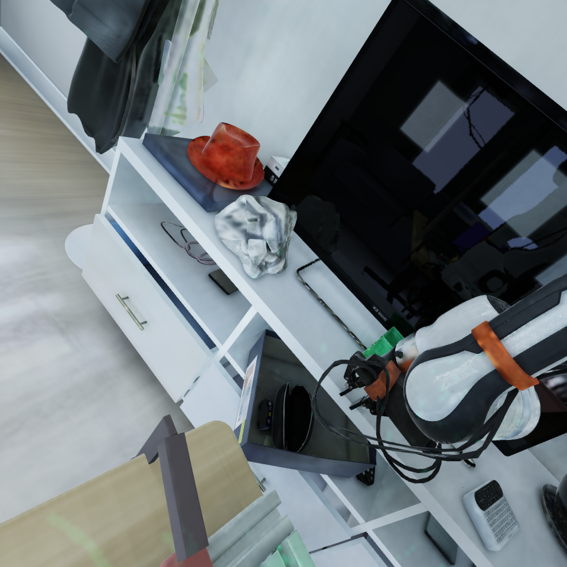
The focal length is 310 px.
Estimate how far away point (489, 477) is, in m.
0.738
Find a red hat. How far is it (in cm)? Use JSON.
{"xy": [232, 162], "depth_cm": 85.7}
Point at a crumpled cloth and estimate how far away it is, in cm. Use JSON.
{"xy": [269, 220], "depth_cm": 71.8}
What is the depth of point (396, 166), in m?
0.731
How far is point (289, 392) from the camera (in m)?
0.801
